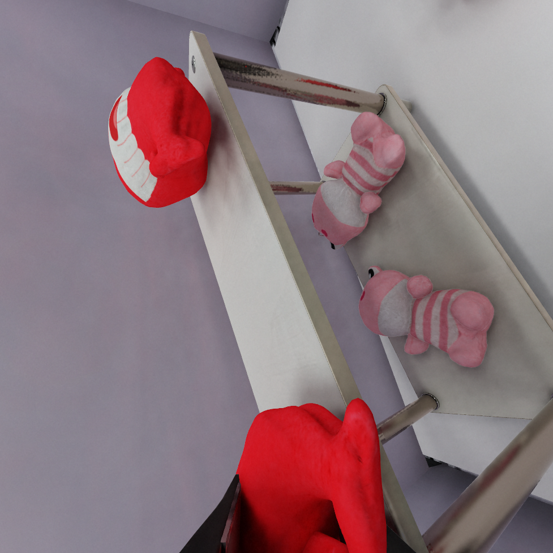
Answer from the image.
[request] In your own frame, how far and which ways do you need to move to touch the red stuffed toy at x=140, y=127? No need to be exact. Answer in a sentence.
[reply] To bring the fingertips to the red stuffed toy at x=140, y=127, the gripper must move 13 cm to the left, 29 cm up and 1 cm forward.
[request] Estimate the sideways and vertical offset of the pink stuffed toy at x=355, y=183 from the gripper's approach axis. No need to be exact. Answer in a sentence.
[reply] To center the pink stuffed toy at x=355, y=183 on the tool axis, the gripper moves 12 cm to the right and 34 cm up.
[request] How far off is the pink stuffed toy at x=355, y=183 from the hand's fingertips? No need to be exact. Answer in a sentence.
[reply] The pink stuffed toy at x=355, y=183 lies roughly 39 cm from the fingertips.
